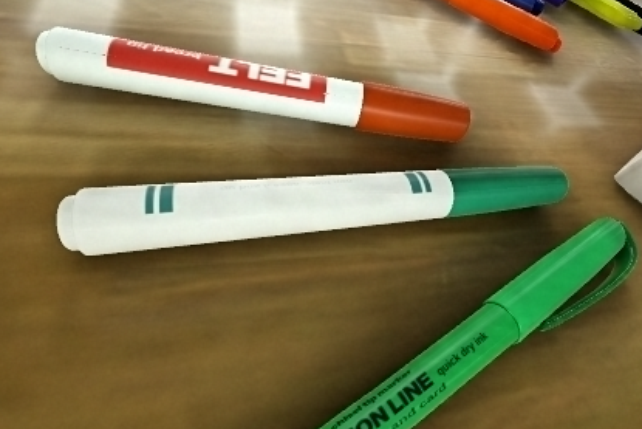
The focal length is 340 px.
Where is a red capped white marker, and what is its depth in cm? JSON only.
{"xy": [314, 93], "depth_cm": 10.3}
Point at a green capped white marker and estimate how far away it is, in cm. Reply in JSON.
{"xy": [153, 223], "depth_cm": 7.1}
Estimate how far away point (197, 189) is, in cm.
7.6
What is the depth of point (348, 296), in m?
0.085
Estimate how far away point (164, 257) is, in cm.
8.1
